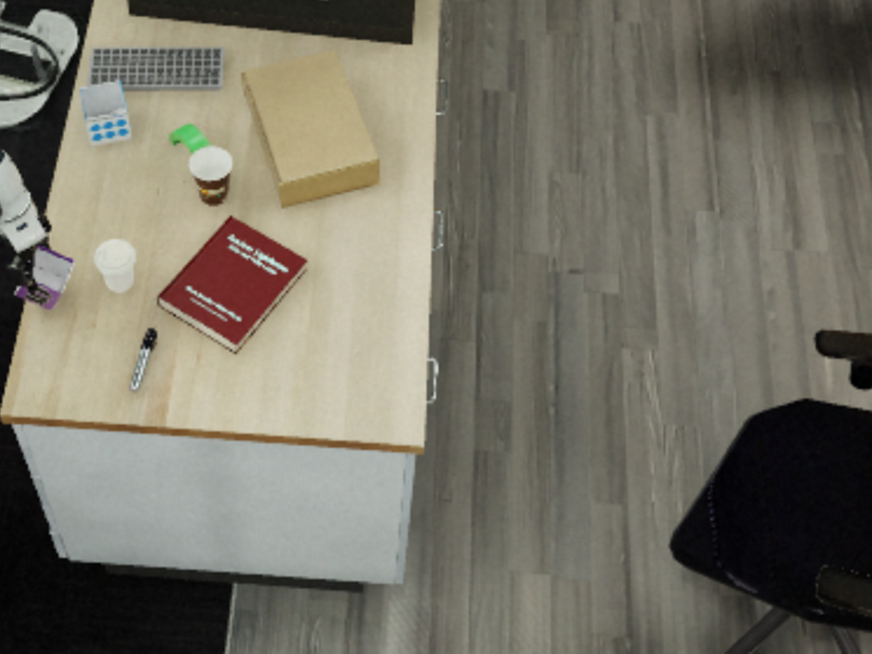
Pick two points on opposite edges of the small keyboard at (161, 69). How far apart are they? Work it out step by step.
Real size ≈ 29.7 cm
Endpoints: (89, 69), (222, 69)
Apparent size = 222 − 89 = 133 px
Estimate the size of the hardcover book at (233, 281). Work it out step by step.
Real size ≈ 24.4 cm
Endpoints: (194, 328), (269, 239)
Apparent size = √((269 − 194)² + (328 − 239)²) = 116 px
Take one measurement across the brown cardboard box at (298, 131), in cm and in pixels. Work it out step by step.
Real size ≈ 22.4 cm
Endpoints: (260, 144), (360, 111)
Apparent size = √((360 − 260)² + (144 − 111)²) = 105 px
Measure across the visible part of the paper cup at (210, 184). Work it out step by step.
Real size ≈ 12.6 cm
Endpoints: (210, 145), (210, 206)
Apparent size = 206 − 145 = 61 px
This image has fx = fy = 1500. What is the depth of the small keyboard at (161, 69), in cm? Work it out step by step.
Distance from the camera = focal length × real size / apparent size = 1500 × 29.7 / 133 = 335.0 cm
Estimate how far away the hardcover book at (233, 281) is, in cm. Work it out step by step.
Distance from the camera = focal length × real size / apparent size = 1500 × 24.4 / 116 = 315.5 cm
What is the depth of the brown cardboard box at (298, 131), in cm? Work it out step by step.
Distance from the camera = focal length × real size / apparent size = 1500 × 22.4 / 105 = 320.0 cm
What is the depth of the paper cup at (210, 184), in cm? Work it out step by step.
Distance from the camera = focal length × real size / apparent size = 1500 × 12.6 / 61 = 309.8 cm
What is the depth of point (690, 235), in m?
4.147
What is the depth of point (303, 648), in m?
3.506
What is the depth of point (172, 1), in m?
3.416
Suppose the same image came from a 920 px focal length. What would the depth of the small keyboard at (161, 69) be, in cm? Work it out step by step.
Distance from the camera = focal length × real size / apparent size = 920 × 29.7 / 133 = 205.4 cm
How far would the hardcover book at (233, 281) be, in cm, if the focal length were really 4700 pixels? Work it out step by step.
Distance from the camera = focal length × real size / apparent size = 4700 × 24.4 / 116 = 988.6 cm
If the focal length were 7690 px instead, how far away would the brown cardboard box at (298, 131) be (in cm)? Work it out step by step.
Distance from the camera = focal length × real size / apparent size = 7690 × 22.4 / 105 = 1640.5 cm
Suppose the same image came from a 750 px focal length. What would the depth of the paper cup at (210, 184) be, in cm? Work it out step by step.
Distance from the camera = focal length × real size / apparent size = 750 × 12.6 / 61 = 154.9 cm
